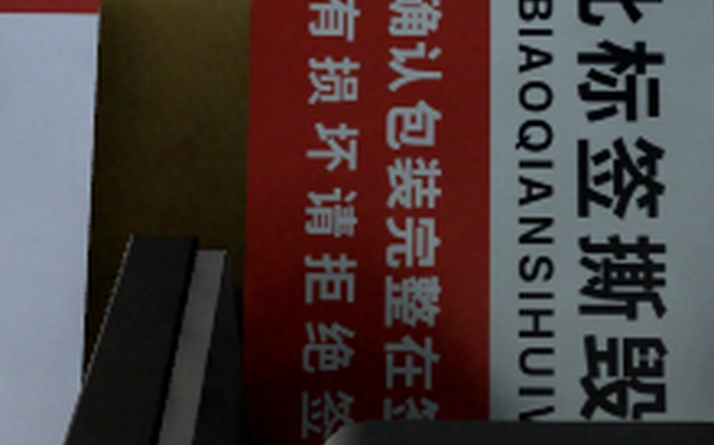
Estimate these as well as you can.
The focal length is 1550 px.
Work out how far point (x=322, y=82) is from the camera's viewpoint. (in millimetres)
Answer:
173
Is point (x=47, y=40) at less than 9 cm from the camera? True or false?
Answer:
false
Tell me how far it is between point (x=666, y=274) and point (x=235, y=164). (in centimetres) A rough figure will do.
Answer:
6
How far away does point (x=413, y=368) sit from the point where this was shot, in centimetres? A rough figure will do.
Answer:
17
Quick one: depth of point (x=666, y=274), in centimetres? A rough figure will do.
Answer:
17
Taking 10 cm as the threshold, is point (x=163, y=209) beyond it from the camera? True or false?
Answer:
true
